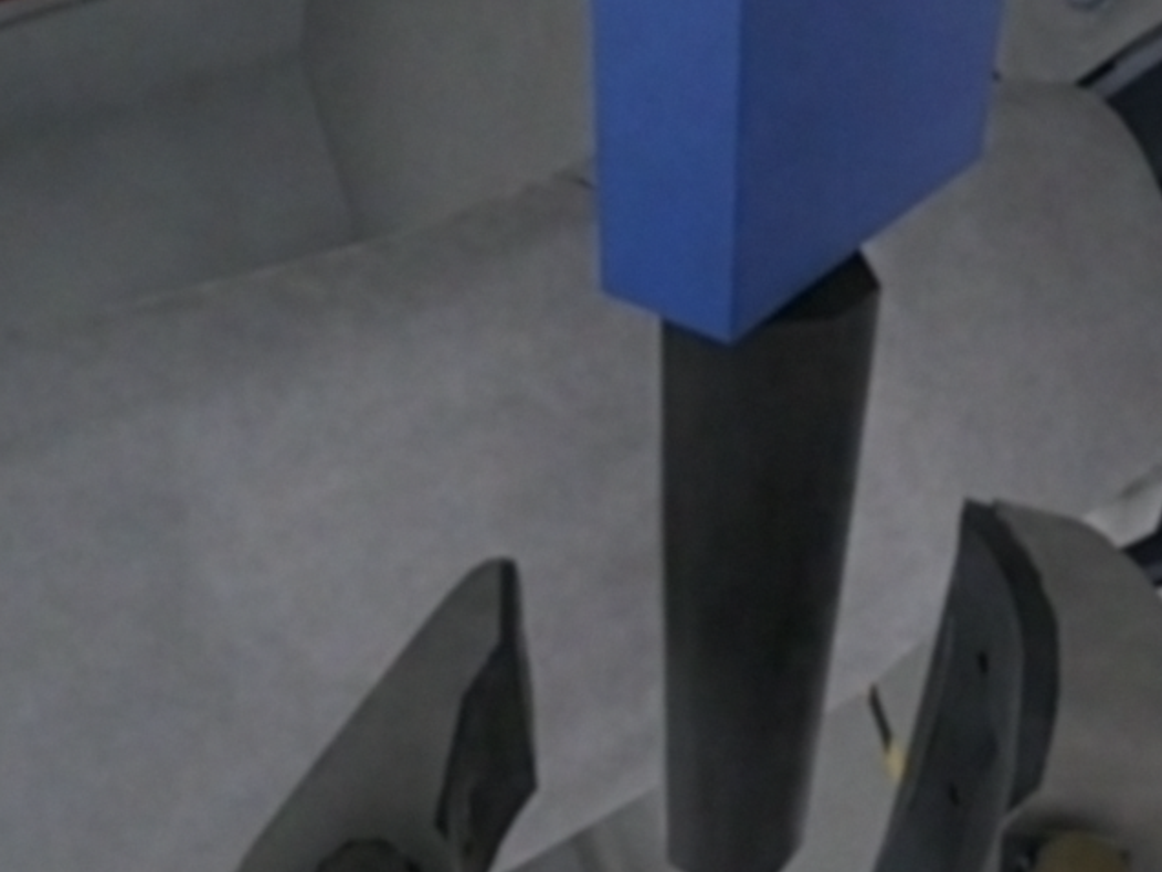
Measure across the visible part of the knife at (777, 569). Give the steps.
Physical span ≈ 2.1 cm
Endpoints: (657, 570), (845, 569)
Apparent span = √((845 − 657)² + (570 − 569)²) = 188 px
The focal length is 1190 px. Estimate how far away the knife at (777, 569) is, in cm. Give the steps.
Depth = focal length × physical span / apparent span = 1190 × 2.1 / 188 = 13.3 cm
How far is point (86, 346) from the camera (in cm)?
30.2
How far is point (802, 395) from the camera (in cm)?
10.6
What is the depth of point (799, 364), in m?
0.103
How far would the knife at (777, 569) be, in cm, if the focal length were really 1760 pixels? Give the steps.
Depth = focal length × physical span / apparent span = 1760 × 2.1 / 188 = 19.7 cm
